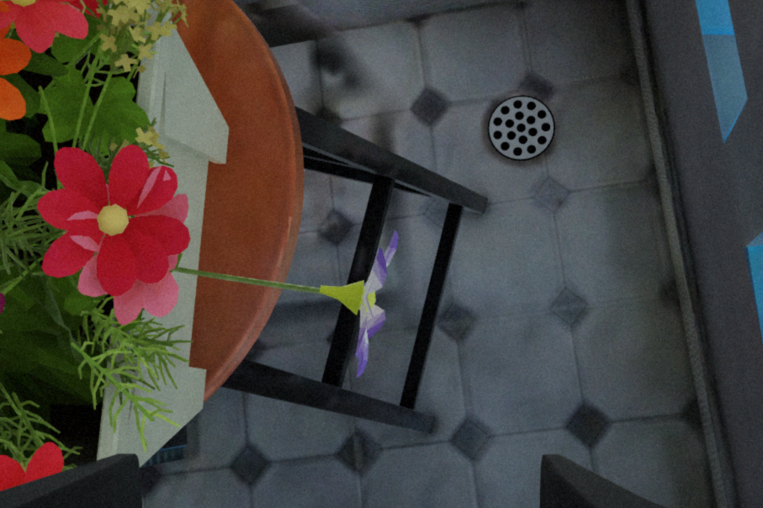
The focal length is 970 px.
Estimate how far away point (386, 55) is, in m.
1.260
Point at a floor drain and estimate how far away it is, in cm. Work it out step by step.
Position in the image: (535, 131)
Edges: (487, 127), (555, 127)
Apparent size = 555 - 487 = 68 px
Real size ≈ 8.3 cm
Distance from the camera = focal length × real size / apparent size = 970 × 8.3 / 68 = 118.4 cm
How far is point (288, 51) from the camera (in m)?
1.285
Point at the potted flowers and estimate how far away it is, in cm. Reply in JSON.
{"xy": [68, 355], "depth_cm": 30.5}
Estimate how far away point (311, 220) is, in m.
1.231
